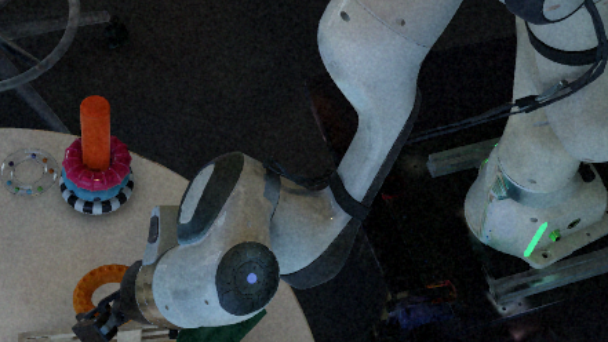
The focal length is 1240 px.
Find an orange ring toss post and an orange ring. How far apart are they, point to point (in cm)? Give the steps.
Orange ring toss post: at (98, 120), depth ≈ 165.8 cm
Orange ring: at (84, 286), depth ≈ 148.6 cm
Offset in the image plane ≈ 18.8 cm
Depth offset = 165.8 − 148.6 = 17.2 cm
Total distance = √(offset in the image plane² + depth offset²) = √(18.8² + 17.2²) = 25.5 cm
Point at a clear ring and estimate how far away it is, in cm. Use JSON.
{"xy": [46, 185], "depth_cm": 178.2}
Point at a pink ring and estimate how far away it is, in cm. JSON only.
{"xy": [116, 168], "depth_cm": 174.0}
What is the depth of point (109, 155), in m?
1.743
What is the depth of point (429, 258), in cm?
176.1
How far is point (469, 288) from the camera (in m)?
1.738
